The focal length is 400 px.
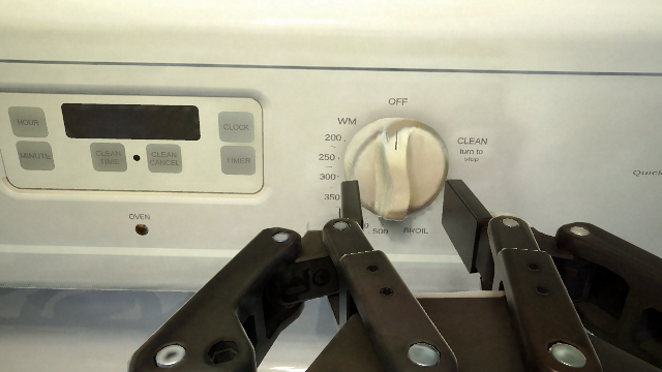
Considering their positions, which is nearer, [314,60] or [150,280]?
[314,60]

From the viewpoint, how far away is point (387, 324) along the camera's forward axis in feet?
0.255

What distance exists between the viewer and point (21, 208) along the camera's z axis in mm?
223

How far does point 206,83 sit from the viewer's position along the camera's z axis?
0.199 meters

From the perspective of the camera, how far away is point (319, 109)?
0.662 feet

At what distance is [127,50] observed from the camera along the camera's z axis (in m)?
0.192

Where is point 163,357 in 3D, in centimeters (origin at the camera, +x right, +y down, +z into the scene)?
(-3.2, 3.3, 7.6)

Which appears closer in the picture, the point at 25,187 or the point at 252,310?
the point at 252,310

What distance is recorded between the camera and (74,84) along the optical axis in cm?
20.0

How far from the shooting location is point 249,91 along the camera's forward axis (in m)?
0.200

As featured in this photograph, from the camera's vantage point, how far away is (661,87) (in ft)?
0.642

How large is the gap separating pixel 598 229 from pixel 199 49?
0.179 meters

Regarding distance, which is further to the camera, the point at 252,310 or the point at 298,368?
the point at 298,368

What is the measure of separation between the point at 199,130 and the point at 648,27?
0.731 feet

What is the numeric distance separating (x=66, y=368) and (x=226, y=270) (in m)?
0.310

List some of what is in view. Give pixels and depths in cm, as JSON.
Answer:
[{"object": "oven dial", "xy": [411, 180], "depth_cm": 20.5}]

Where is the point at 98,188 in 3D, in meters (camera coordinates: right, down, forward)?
(-0.129, 0.001, 0.222)

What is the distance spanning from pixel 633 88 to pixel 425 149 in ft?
0.346
